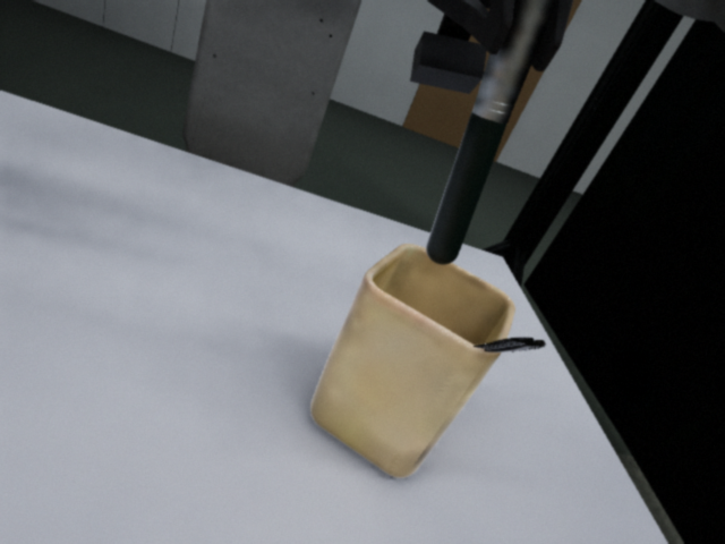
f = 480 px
> What's the z-distance of the eyebrow comb brush @ [493, 346] from the camera? Reply in plain English.
Somewhere near 219 mm.
> The black makeup brush @ [479, 141] — depth? Reply in plain English.
About 214 mm.
> From where this photo was taken, how far away is the beige square cup @ [418, 315]? Reply in plain English.
236 mm, roughly.
